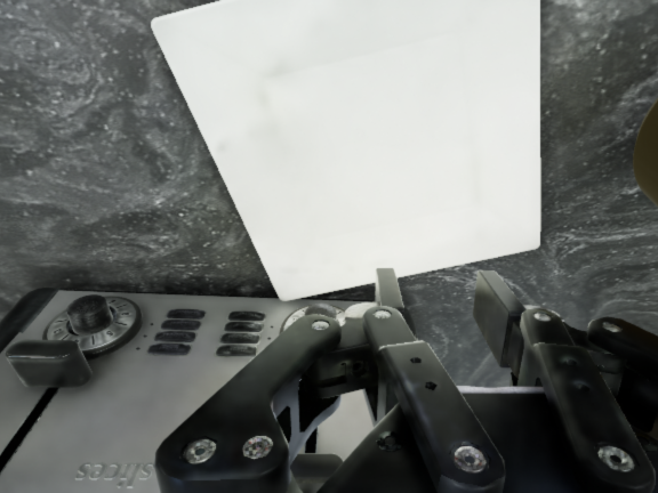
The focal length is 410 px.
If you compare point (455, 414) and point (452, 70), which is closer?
point (455, 414)

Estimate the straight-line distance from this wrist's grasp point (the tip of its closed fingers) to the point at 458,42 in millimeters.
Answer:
132

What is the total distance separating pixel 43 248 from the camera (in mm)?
302

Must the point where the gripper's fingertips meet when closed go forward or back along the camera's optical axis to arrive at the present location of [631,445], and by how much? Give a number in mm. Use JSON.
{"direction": "back", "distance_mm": 99}

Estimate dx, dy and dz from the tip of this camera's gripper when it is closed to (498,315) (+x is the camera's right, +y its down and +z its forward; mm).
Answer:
(15, 6, -31)

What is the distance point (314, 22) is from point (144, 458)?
225 mm

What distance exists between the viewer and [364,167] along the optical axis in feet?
0.812

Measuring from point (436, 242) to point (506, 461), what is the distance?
0.205m

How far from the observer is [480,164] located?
0.792ft

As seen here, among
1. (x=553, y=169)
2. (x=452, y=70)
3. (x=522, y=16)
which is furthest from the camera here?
(x=553, y=169)

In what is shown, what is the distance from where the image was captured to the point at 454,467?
0.213 feet

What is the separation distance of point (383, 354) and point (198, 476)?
0.046 metres

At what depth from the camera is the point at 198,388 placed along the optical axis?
23.9 cm

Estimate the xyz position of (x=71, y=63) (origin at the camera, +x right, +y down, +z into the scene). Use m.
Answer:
(-0.135, -0.097, 0.233)

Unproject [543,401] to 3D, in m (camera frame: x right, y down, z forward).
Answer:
(0.048, 0.035, 0.088)

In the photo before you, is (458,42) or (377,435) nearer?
(377,435)

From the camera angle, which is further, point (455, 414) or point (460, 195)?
point (460, 195)

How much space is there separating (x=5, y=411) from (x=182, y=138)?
0.169 m

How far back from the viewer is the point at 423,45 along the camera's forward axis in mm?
208

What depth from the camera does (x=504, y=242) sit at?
0.869 ft

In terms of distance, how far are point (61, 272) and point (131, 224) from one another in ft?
0.238

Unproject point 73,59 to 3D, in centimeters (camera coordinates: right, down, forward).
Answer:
(-13.3, -9.9, 23.2)

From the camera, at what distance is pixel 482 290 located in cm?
15.4

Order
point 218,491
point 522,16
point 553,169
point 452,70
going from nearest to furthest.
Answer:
point 218,491 → point 522,16 → point 452,70 → point 553,169

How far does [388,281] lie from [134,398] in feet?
0.548

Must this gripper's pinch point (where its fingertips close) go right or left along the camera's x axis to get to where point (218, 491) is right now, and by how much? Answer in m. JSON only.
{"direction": "left", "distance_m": 0.063}

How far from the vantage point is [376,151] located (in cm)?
24.1
